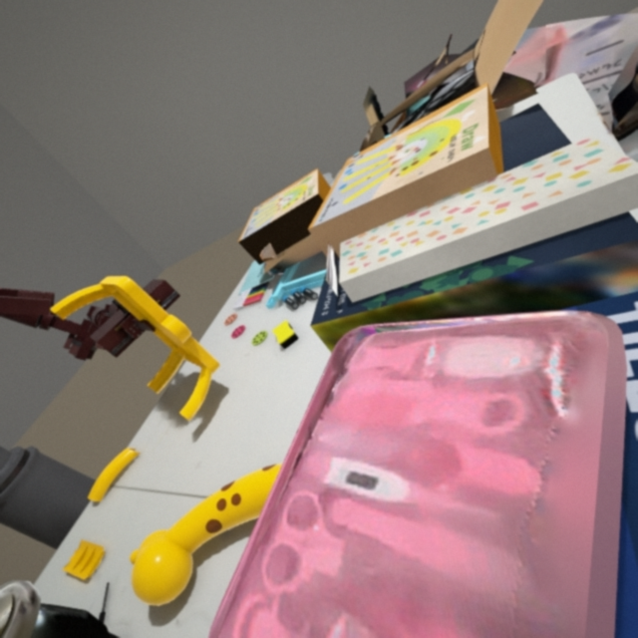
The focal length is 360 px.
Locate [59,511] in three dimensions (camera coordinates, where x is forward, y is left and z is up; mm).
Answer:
(859, 612, -455)

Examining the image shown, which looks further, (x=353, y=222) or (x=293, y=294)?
(x=293, y=294)

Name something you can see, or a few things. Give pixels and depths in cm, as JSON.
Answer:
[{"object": "patterned notebook", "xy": [431, 231], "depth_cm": 33.8}, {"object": "open toy box", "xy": [286, 226], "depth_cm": 70.8}]

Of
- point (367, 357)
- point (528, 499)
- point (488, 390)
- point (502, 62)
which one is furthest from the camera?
point (502, 62)

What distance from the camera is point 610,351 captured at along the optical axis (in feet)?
0.577

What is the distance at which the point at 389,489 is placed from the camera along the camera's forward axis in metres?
0.194

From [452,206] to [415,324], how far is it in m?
0.144

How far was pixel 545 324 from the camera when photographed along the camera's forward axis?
0.686 feet

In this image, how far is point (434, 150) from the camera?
1.300 ft

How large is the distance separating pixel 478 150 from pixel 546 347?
0.221 m

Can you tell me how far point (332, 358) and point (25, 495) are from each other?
92.2 centimetres

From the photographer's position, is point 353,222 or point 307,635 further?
point 353,222

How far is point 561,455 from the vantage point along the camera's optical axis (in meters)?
0.160

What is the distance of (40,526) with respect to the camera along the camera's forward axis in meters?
0.842

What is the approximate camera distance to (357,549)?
7.15 inches

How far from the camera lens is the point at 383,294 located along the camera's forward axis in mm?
358

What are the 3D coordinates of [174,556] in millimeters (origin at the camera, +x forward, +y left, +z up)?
(349, 138, -228)

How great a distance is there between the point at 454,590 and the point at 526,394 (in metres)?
0.097
